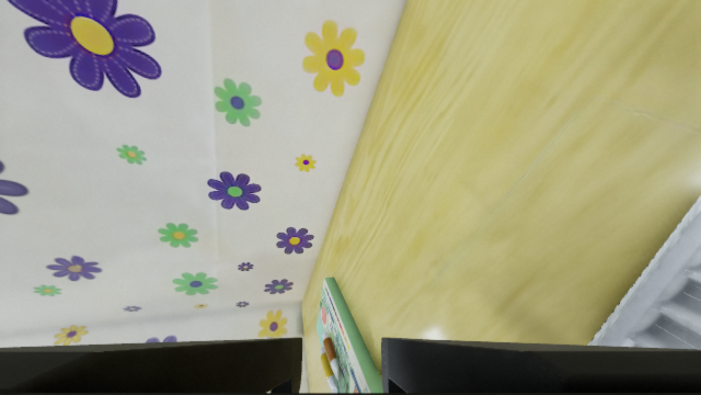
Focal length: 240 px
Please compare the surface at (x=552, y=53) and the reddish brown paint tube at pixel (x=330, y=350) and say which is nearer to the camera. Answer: The surface at (x=552, y=53)
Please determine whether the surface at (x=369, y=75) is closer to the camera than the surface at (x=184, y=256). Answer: Yes
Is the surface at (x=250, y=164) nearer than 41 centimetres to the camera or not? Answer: Yes
